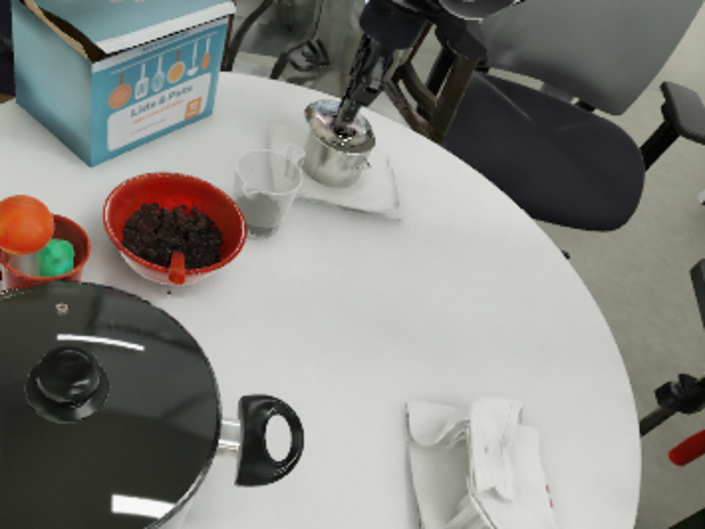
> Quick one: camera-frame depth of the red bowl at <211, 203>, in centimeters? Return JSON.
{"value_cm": 80.9}
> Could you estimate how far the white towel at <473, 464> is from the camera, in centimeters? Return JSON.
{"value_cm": 63.2}
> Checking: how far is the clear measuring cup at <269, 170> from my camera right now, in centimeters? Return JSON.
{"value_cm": 85.9}
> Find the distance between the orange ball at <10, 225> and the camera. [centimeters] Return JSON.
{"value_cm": 59.0}
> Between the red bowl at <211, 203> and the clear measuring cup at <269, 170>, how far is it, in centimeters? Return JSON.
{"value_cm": 9.3}
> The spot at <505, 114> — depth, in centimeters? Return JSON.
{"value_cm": 168.7}
